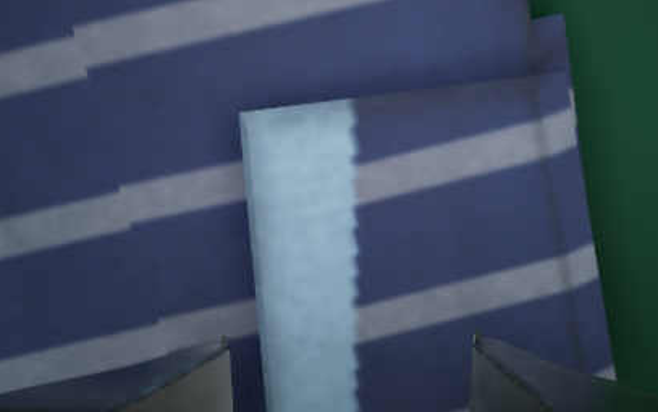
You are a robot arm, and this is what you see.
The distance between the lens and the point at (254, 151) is 179mm.
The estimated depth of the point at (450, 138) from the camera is 181mm.
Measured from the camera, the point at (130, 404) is 118mm away.
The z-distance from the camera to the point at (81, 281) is 191mm.
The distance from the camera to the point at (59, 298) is 192mm.
